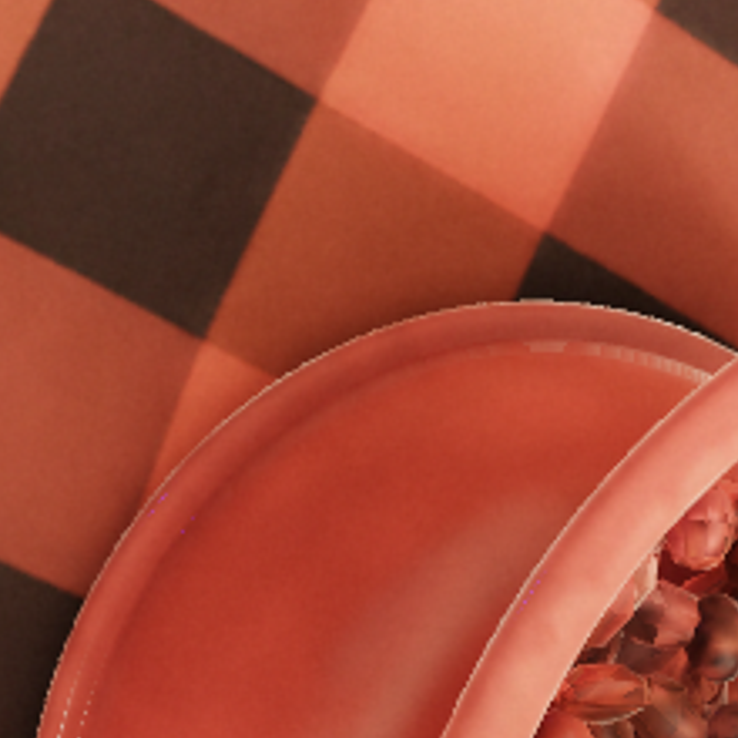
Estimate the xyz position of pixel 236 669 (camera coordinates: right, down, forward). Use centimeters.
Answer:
(-1.7, 3.8, 21.6)

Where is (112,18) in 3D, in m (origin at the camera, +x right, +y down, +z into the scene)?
(-0.036, -0.049, 0.247)

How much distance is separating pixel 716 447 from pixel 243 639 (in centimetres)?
8.7

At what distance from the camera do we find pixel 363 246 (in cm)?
26.0

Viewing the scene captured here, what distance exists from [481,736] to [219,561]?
3.76 inches

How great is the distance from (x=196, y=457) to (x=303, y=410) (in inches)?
0.68

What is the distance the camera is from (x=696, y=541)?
18.1cm

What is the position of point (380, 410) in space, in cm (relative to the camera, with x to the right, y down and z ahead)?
(0.2, 0.6, 24.2)

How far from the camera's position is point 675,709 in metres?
0.179

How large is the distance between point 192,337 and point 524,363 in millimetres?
48

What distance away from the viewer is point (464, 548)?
0.212m

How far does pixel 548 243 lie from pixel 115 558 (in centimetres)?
8.4

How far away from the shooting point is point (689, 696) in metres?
0.180

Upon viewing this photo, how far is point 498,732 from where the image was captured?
14.0 cm

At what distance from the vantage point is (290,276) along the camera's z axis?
0.836 feet

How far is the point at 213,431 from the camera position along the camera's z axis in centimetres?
24.9

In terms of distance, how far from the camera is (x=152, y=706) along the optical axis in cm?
22.4
